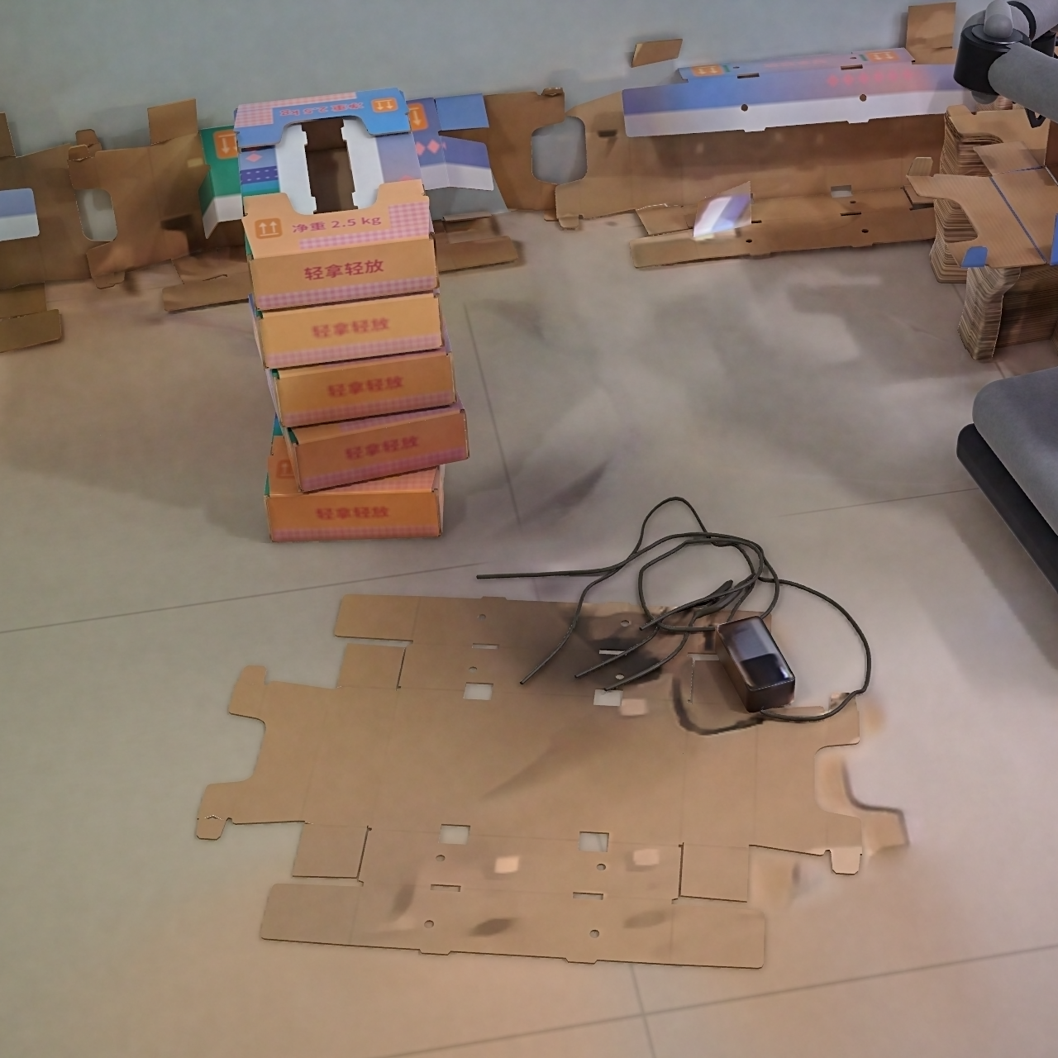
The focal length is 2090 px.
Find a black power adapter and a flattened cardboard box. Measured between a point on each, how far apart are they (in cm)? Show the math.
Black power adapter: at (753, 640), depth ≈ 278.5 cm
Flattened cardboard box: at (592, 779), depth ≈ 267.0 cm
Gap across the image ≈ 27.7 cm
Depth gap = 278.5 − 267.0 = 11.5 cm
Distance = √(gap across the image² + depth gap²) = √(27.7² + 11.5²) = 30.0 cm
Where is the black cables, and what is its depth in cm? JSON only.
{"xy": [730, 539], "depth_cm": 298.9}
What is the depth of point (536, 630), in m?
2.878
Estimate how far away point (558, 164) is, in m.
3.625
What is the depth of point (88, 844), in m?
2.628
